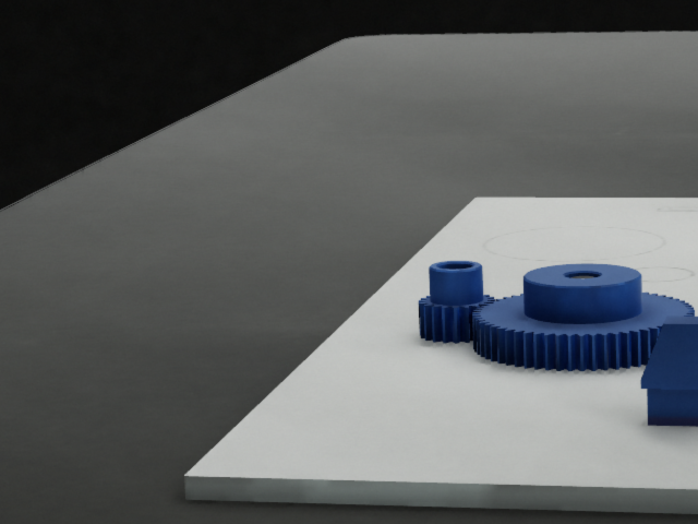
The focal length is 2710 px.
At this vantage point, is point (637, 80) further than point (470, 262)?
Yes

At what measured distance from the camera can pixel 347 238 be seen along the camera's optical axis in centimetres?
97.6

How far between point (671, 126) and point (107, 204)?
0.28 metres

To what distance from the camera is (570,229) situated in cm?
94.3

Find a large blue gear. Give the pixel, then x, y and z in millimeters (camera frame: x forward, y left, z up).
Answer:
(598, 320), at (749, -69, -16)

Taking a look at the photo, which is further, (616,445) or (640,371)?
(640,371)

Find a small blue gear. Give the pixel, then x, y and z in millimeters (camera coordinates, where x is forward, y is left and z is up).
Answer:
(446, 323), at (776, -28, -18)

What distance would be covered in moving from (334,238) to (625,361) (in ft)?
0.84

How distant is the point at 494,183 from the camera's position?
108.0cm

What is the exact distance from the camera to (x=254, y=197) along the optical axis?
1.07 metres

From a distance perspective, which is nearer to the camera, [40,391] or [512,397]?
[512,397]

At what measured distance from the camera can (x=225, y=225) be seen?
1.01m

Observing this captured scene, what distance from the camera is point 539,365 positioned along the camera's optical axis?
74.1 cm

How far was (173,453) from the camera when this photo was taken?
0.69 m

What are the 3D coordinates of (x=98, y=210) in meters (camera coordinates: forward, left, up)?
(1.055, 0.097, 0.020)

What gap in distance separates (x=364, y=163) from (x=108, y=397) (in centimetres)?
40.5

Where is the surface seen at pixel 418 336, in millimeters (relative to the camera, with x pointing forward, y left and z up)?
(787, -20, -22)

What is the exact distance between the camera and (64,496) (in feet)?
2.16

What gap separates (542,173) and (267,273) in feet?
0.71
